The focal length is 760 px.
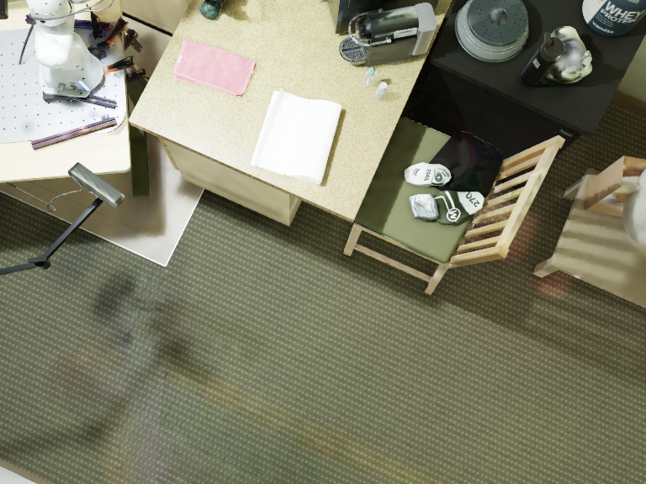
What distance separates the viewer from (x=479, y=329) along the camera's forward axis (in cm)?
335.5

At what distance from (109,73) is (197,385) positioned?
1358 millimetres

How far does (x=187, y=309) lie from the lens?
10.887ft

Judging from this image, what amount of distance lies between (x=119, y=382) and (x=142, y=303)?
35.1 cm

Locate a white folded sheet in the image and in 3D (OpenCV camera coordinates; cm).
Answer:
(312, 122), at (-3.6, -40.6, 257.0)

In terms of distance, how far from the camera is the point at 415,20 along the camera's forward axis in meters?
2.447

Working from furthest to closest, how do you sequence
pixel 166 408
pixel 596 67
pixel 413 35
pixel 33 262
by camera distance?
pixel 166 408, pixel 596 67, pixel 413 35, pixel 33 262

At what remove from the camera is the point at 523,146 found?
9.986 ft

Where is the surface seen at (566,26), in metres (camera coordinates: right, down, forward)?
(0.838, -0.743, 2.629)

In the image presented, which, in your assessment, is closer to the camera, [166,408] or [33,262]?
[33,262]

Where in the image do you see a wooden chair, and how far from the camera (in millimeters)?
(386, 203), 2750 millimeters

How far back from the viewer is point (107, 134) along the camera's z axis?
2681 millimetres

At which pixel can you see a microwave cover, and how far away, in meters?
(493,18), 2.651 meters

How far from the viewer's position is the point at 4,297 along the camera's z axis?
3.295m

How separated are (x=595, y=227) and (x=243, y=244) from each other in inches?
59.11

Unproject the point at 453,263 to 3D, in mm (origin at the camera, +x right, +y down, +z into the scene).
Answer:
(465, 76, 2710)

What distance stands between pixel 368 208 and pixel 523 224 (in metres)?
1.031

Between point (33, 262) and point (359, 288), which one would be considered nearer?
point (33, 262)

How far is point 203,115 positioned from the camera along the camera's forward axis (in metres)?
2.594

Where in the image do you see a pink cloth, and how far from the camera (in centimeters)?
(206, 74), 261.7 centimeters

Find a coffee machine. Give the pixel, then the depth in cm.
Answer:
[415,27], 246.0 cm

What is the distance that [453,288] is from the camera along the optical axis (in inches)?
133.30
